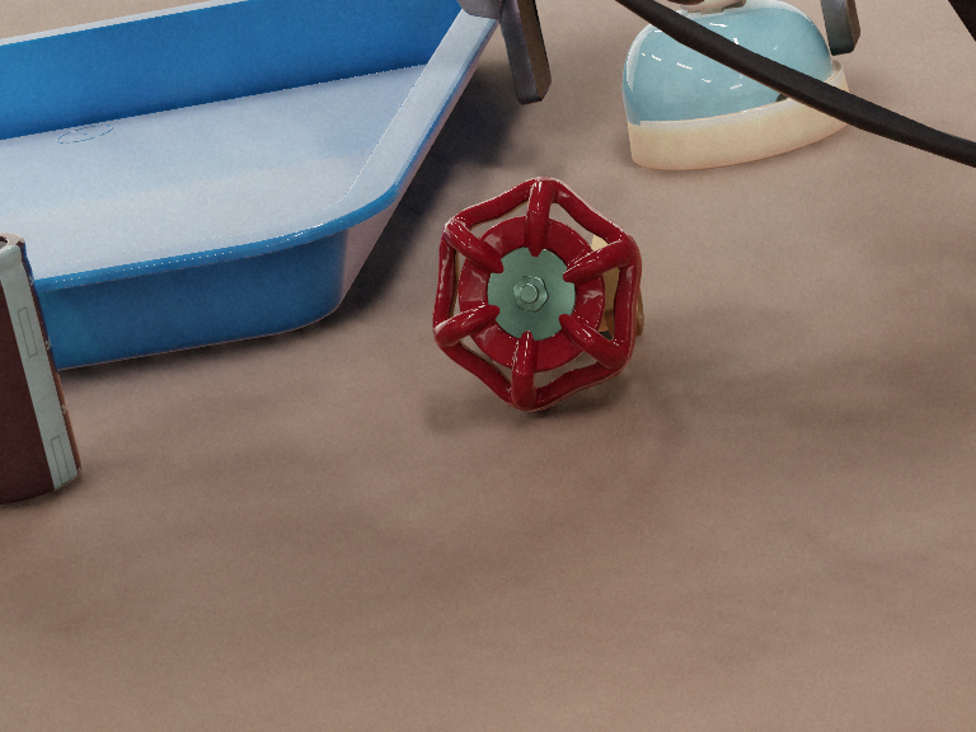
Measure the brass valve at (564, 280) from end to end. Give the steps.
Real span ~ 5.3 cm
Edge pixels: (435, 342), (637, 246)
Span in the image = sqrt((637 - 435)**2 + (342 - 246)**2) = 224 px
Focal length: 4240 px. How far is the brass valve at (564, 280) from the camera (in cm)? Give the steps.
Depth = focal length * real span / span in the image = 4240 * 5.3 / 224 = 100.3 cm
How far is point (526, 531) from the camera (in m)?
0.92
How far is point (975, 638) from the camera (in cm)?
80.8
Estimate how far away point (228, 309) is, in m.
1.11
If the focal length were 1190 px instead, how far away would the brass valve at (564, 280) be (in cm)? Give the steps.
Depth = focal length * real span / span in the image = 1190 * 5.3 / 224 = 28.2 cm
